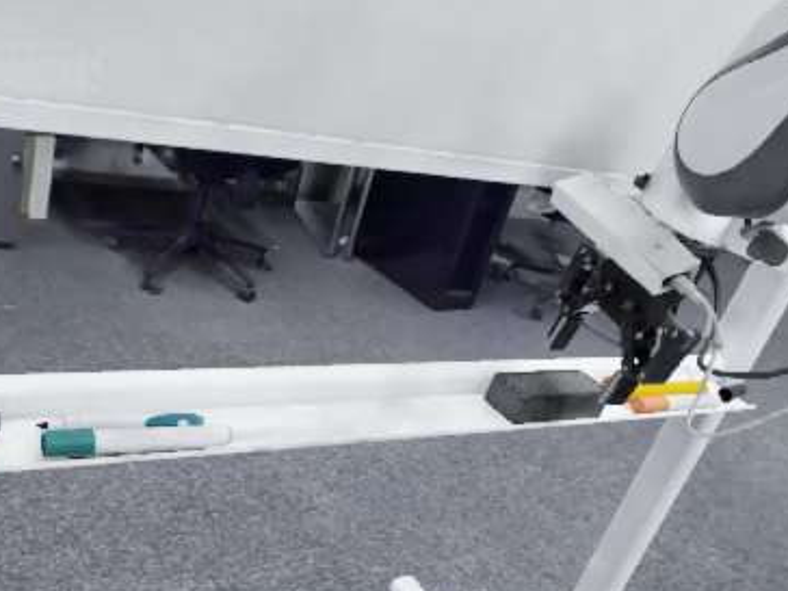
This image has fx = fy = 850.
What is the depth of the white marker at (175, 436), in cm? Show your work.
True span ≈ 10.4 cm
Edges: (95, 441), (231, 434)
Apparent span = sqrt((231 - 95)^2 + (441 - 434)^2) = 136 px
Distance from the camera = focal length * true span / apparent span = 850 * 10.4 / 136 = 65.0 cm
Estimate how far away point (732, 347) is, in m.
1.037
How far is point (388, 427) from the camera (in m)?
0.746
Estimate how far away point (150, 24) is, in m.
0.520
